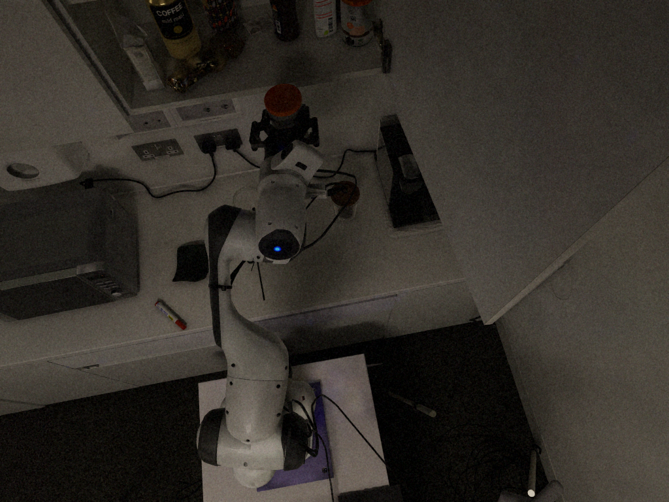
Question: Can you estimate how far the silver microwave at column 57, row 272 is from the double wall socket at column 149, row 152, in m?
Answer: 0.481

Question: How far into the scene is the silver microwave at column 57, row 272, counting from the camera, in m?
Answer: 1.298

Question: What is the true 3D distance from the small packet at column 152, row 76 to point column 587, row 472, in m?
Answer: 1.953

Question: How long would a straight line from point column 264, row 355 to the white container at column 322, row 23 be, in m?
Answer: 0.735

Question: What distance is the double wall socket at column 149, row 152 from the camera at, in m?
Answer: 1.516

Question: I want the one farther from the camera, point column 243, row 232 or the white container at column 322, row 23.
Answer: white container at column 322, row 23

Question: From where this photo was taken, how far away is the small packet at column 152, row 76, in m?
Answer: 0.968

